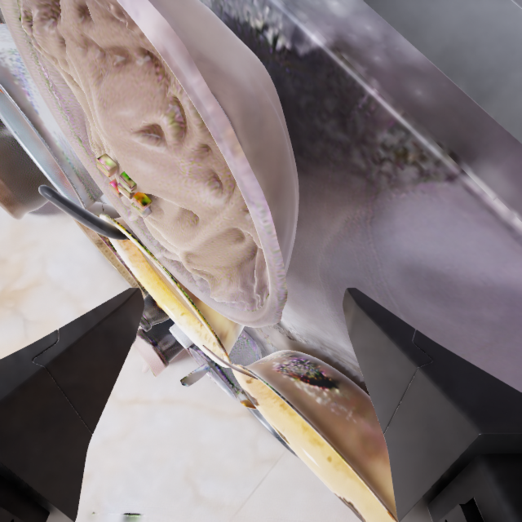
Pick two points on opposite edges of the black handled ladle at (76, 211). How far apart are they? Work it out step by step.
True size ~ 8.8 cm
Edges: (38, 189), (122, 239)
Apparent size = sqrt((122 - 38)**2 + (239 - 189)**2) = 98 px
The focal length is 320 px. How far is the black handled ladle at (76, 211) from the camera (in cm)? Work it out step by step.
Distance from the camera = focal length * true size / apparent size = 320 * 8.8 / 98 = 28.7 cm
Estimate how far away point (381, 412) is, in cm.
10.4
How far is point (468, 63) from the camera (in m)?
0.56
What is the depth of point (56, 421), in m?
0.09
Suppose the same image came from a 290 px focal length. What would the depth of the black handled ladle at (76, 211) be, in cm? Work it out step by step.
Distance from the camera = focal length * true size / apparent size = 290 * 8.8 / 98 = 26.0 cm
